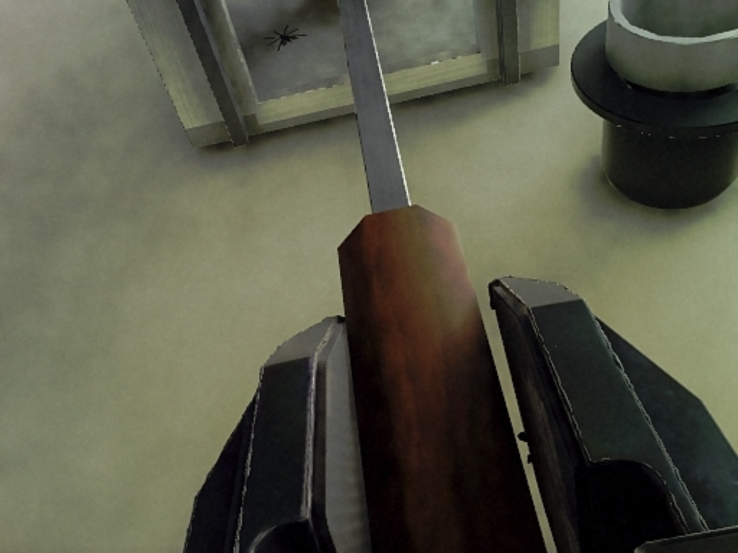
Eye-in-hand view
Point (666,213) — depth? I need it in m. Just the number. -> 0.186
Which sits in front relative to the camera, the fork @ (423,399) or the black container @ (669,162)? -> fork
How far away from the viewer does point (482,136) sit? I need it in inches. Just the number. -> 8.6
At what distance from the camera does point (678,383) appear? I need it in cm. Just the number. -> 7.8
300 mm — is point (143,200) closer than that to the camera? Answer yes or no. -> Yes.
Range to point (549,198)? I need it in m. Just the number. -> 0.197
